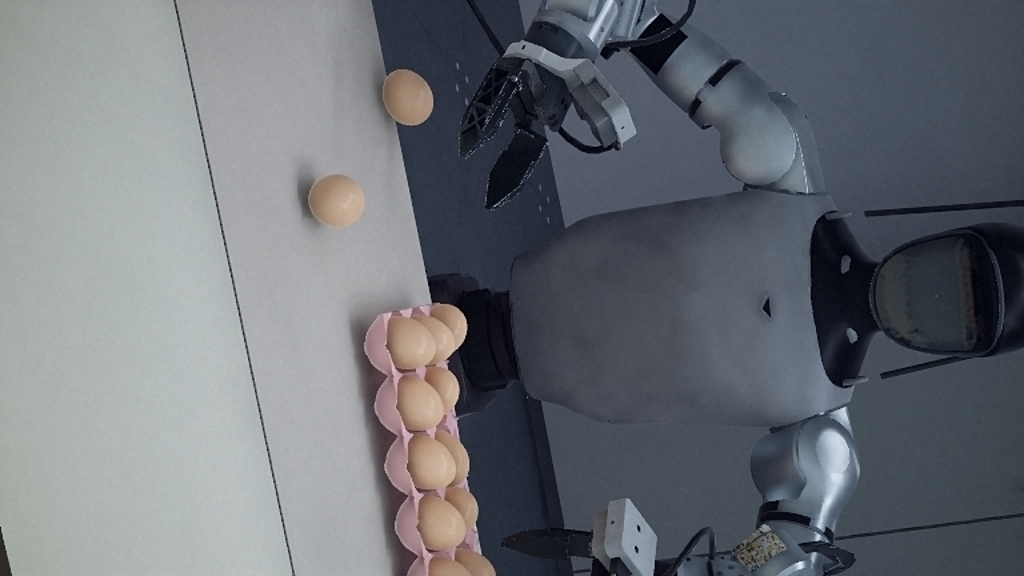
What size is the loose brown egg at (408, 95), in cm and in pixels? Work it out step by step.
Real size ≈ 4.5 cm
Endpoints: (408, 71), (408, 125)
Apparent size = 125 − 71 = 54 px
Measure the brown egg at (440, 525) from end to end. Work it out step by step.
Real size ≈ 4.0 cm
Endpoints: (440, 498), (440, 550)
Apparent size = 550 − 498 = 52 px
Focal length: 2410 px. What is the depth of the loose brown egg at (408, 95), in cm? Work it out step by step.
Depth = focal length × real size ÷ apparent size = 2410 × 4.5 ÷ 54 = 200.8 cm
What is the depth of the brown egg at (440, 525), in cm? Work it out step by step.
Depth = focal length × real size ÷ apparent size = 2410 × 4.0 ÷ 52 = 185.4 cm
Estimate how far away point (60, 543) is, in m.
1.365
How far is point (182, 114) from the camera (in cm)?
160.9
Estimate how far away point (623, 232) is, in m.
2.126
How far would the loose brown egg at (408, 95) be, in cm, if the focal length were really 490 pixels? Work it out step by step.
Depth = focal length × real size ÷ apparent size = 490 × 4.5 ÷ 54 = 40.8 cm
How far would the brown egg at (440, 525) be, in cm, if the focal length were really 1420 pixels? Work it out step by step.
Depth = focal length × real size ÷ apparent size = 1420 × 4.0 ÷ 52 = 109.2 cm
